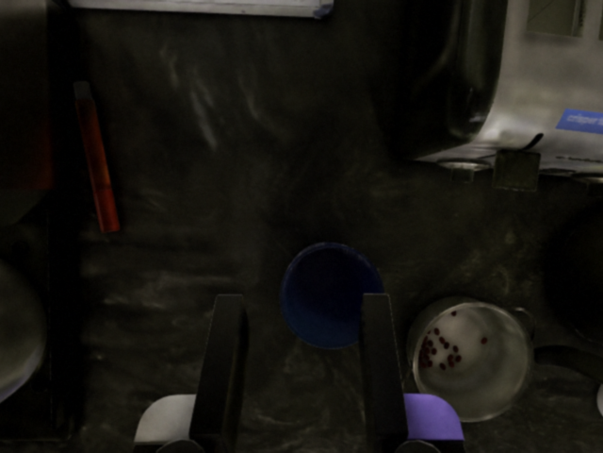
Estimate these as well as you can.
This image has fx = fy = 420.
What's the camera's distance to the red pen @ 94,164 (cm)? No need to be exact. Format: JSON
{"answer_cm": 42}
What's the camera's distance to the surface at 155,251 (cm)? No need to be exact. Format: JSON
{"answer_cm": 45}
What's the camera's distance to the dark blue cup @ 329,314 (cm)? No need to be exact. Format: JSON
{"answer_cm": 41}
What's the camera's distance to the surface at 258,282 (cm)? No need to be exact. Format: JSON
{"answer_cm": 45}
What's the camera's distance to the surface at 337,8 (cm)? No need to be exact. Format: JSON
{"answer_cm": 43}
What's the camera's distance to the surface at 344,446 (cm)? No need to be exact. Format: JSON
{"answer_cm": 47}
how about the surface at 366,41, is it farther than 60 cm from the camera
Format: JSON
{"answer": false}
